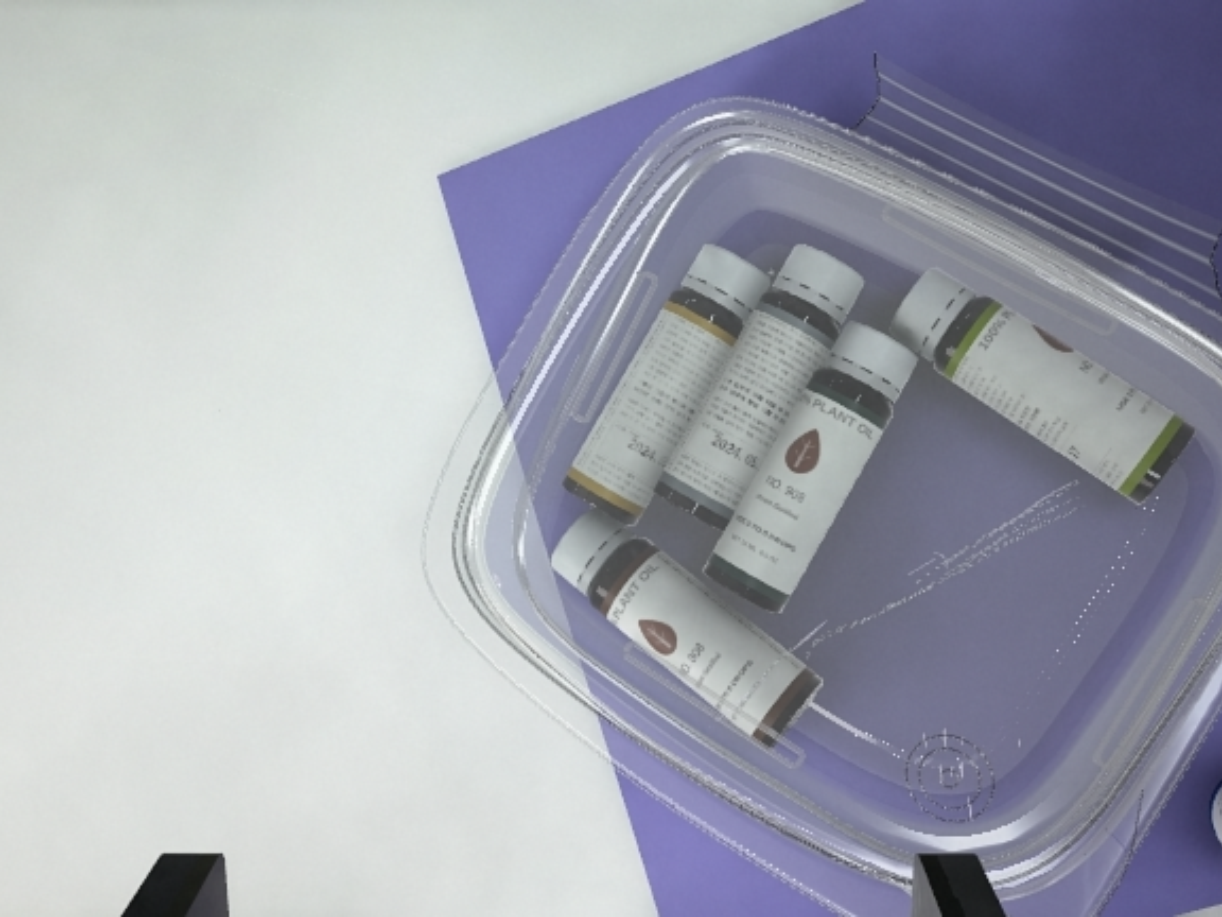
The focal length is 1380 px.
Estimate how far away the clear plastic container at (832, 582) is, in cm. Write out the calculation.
Real size ≈ 18.2 cm
Edge pixels: (689, 821), (1084, 161)
Size in pixels = √((1084 − 689)² + (821 − 161)²) = 769 px
Depth = focal length × real size / size in pixels = 1380 × 18.2 / 769 = 32.7 cm
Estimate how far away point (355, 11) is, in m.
0.436
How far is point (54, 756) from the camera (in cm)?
43.3
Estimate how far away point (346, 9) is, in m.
0.436
